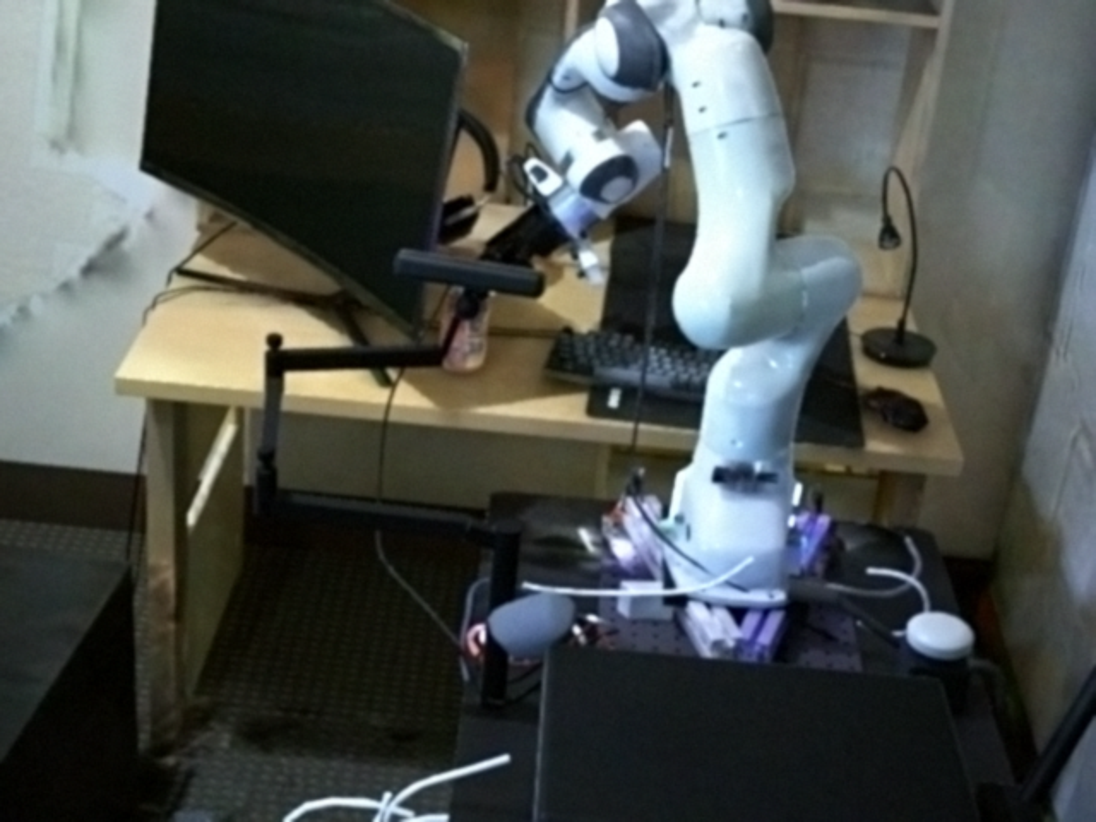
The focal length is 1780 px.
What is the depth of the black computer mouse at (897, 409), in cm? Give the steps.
True span ≈ 11.0 cm
Edges: (861, 393), (927, 423)
Span in pixels = √((927 − 861)² + (423 − 393)²) = 72 px
Distance = focal length × true span ÷ span in pixels = 1780 × 11.0 ÷ 72 = 271.9 cm
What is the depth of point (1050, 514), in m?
3.21
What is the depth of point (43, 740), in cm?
240.5
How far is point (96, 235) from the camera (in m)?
3.38
